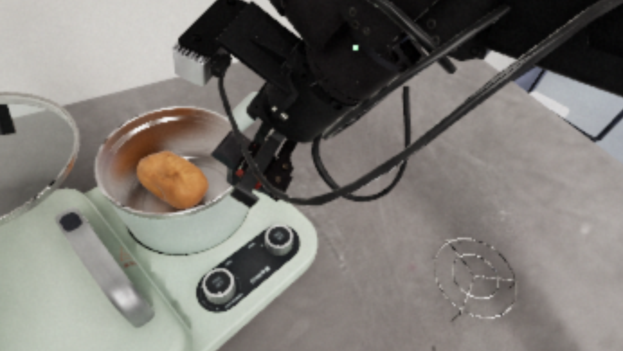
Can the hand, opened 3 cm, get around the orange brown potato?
No
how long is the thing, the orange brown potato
8.7 cm
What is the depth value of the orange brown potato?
42.9 cm
